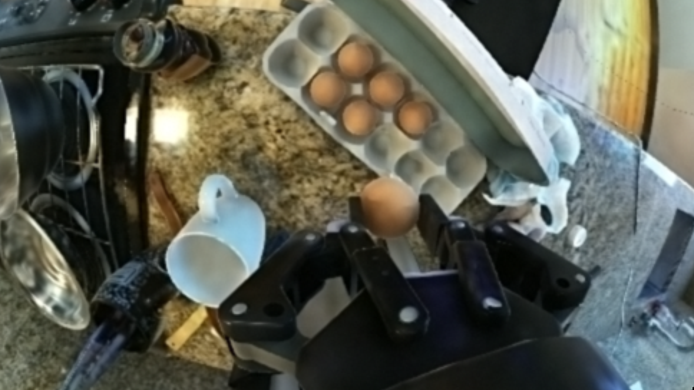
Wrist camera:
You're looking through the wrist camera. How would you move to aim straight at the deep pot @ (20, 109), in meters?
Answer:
left: 0.359, then up: 0.085
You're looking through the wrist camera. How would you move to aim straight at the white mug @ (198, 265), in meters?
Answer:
left: 0.189, then down: 0.120
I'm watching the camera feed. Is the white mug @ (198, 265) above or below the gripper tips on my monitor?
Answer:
below
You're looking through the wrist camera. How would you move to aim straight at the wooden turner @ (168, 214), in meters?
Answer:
left: 0.257, then down: 0.087
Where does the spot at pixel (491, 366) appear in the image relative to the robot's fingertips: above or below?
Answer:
below
